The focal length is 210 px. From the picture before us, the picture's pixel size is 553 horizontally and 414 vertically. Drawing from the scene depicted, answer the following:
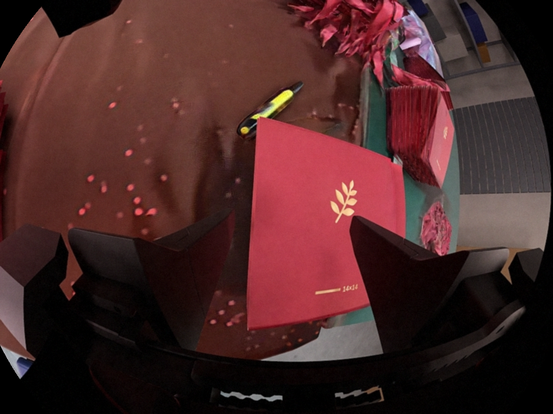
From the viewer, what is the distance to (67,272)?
0.10m

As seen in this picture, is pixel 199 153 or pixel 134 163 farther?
pixel 199 153

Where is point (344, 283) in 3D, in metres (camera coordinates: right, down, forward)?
(0.052, 0.058, 0.150)

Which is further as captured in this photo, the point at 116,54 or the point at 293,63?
the point at 293,63

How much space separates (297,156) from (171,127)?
4.18 inches

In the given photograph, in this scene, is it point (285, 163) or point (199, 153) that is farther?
point (199, 153)

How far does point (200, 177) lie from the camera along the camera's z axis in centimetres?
16.6

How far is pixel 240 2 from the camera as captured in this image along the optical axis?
0.596ft

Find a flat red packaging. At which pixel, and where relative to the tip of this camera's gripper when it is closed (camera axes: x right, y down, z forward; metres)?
(304, 187), offset (0.009, -0.021, 0.028)

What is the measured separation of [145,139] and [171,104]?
3.8 cm

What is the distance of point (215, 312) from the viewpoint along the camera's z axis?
17.3 centimetres

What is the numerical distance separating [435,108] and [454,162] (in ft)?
2.40

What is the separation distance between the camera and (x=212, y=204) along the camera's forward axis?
0.17 m

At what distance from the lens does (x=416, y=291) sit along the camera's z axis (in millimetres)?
56

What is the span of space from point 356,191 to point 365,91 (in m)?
0.23

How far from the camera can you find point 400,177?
204mm

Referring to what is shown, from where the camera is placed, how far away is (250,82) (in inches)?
7.50

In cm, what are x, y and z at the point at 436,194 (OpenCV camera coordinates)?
(44.9, -3.6, 48.3)
